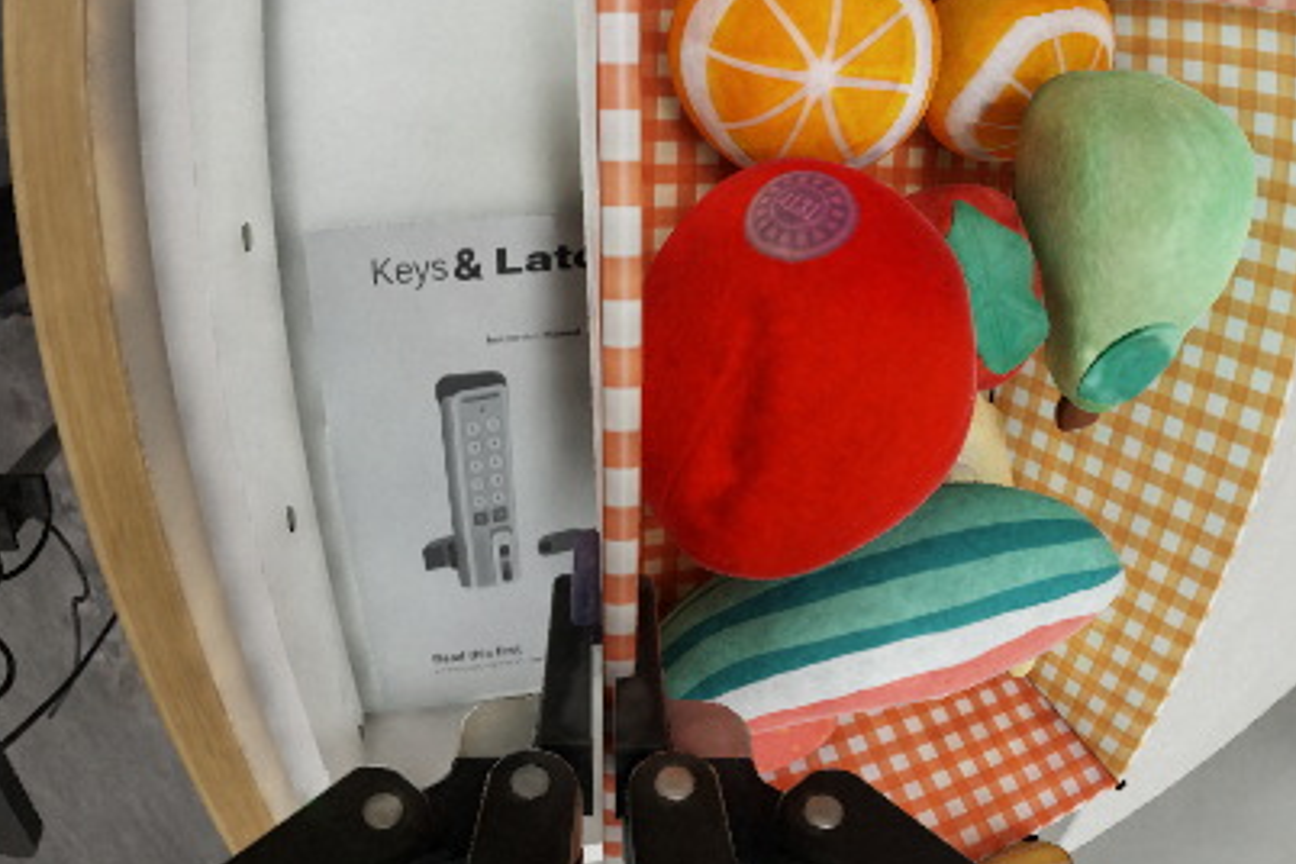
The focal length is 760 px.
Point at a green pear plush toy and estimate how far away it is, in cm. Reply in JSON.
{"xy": [1149, 178], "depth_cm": 11.5}
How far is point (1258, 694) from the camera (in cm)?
27.4
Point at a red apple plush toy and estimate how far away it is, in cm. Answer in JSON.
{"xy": [820, 294], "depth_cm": 11.5}
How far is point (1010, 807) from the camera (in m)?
0.18
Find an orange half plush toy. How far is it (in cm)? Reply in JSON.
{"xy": [739, 33], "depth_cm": 13.8}
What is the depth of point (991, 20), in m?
0.15
